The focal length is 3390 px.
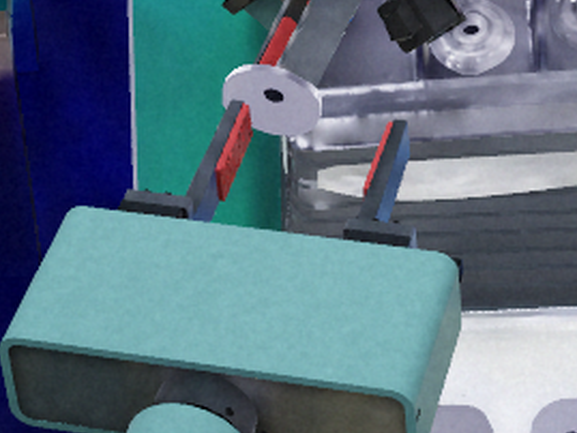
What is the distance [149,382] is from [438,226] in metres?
0.460

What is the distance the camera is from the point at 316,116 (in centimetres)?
135.3

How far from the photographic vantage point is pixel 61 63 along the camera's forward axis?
2.712m

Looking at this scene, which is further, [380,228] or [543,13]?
[543,13]

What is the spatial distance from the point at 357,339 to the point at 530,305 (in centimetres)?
51.8

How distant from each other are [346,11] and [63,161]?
130.7 centimetres

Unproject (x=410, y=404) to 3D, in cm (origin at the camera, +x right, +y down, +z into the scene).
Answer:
(4.3, 6.5, 118.2)

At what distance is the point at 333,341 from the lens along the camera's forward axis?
3.939 feet

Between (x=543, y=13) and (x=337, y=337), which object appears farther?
(x=543, y=13)

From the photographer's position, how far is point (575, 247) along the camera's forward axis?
1.665 m

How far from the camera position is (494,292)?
1701mm

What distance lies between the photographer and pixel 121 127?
2679 mm

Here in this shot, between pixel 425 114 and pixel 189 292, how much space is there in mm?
375

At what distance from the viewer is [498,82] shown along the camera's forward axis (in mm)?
1583

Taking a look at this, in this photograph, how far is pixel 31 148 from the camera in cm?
266.9

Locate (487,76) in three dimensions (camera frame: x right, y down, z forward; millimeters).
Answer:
(93, -66, 1582)

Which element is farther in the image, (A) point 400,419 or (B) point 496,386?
(B) point 496,386
